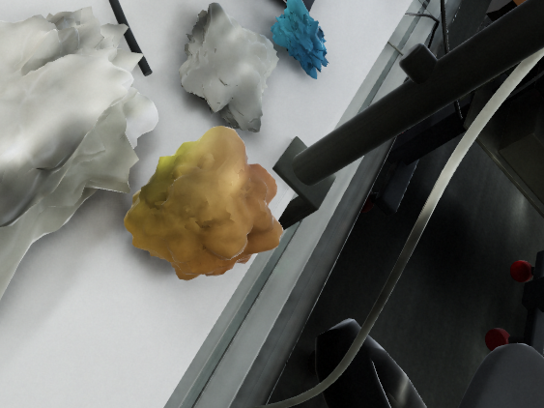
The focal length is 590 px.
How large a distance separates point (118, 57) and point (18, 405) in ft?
0.59

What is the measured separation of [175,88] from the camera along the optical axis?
38.6cm

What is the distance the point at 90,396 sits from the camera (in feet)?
0.91

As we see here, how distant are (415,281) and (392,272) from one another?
132.4 centimetres

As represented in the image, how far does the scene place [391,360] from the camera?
69.1 cm

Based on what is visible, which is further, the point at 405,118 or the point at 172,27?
the point at 172,27

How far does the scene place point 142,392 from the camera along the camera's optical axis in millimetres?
292

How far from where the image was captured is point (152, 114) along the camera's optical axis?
34.2 cm

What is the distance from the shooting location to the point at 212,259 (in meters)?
0.29

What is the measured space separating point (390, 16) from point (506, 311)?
153.2 cm

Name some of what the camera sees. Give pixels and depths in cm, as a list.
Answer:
- orange-yellow lumpy ball (205, 208): 28.0 cm

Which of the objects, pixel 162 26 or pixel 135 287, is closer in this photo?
pixel 135 287

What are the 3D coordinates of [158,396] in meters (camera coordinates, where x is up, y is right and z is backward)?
(-0.096, -0.056, -0.296)

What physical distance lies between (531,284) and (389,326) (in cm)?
55.6

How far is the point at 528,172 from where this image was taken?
129.0cm

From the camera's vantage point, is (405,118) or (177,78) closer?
(405,118)

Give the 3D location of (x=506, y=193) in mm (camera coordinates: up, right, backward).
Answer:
(38, 880, -2203)

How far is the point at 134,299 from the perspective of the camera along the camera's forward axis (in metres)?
0.31
